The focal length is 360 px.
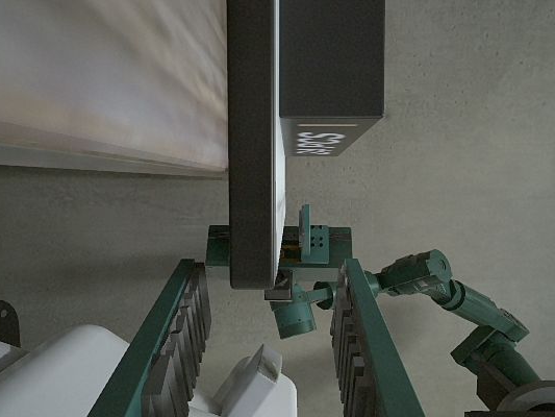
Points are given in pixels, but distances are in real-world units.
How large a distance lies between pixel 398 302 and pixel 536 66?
30.56 inches

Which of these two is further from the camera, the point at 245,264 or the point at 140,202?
the point at 140,202

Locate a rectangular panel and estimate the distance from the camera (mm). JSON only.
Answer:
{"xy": [254, 195], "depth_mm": 91}

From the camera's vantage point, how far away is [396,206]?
1016mm

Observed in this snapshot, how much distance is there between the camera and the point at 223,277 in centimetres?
42.8

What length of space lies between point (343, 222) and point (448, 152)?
35.9 cm

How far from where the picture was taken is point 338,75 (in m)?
0.131

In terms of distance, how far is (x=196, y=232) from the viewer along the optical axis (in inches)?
40.65

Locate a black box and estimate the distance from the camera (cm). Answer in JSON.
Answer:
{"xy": [324, 82], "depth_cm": 13.2}

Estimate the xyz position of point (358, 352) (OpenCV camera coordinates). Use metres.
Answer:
(0.018, 0.031, 0.077)

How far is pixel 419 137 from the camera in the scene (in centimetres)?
100.1

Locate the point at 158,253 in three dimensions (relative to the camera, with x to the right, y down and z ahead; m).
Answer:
(-0.341, 0.131, 1.039)

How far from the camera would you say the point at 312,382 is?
105.6 cm

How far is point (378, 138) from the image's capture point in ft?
3.293

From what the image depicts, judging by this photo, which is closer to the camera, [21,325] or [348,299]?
[348,299]

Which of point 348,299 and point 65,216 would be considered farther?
point 65,216

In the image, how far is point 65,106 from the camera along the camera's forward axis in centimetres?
2.6

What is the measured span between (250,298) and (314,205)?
1.080ft

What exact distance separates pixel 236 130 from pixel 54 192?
3.707ft
